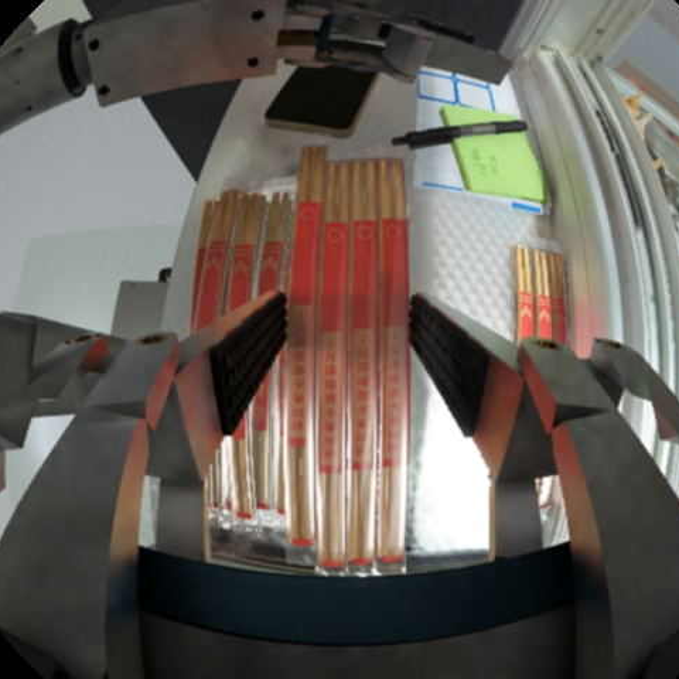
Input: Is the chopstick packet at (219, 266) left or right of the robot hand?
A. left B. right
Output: A
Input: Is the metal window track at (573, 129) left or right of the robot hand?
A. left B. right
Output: B
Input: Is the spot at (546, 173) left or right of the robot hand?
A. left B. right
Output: B
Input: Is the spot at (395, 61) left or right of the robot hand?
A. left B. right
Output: B
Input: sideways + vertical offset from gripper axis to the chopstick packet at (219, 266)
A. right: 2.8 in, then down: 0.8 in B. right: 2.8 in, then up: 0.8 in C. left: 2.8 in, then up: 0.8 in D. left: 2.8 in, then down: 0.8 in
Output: C
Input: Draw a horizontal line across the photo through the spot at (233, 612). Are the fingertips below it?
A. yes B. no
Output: B
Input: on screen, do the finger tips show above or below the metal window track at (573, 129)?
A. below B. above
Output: A
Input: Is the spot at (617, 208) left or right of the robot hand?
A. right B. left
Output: A
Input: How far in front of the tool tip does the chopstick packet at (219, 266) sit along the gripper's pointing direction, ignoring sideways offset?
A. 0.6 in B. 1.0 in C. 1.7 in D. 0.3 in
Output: C
